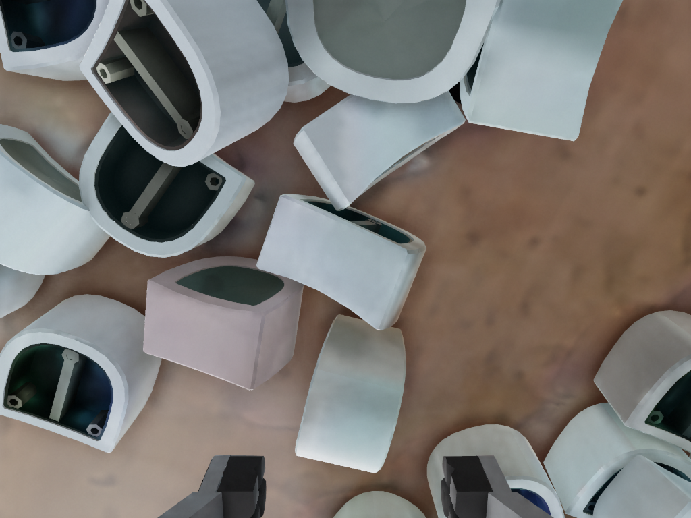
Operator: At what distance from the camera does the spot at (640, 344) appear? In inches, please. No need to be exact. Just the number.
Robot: 7
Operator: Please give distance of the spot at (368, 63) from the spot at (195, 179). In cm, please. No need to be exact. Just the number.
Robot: 7
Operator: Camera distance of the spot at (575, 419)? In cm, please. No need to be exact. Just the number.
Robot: 20
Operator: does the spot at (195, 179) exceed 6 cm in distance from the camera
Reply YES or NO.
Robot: YES
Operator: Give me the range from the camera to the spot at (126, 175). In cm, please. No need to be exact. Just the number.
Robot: 16
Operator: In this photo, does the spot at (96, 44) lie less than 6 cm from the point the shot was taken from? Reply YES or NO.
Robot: NO
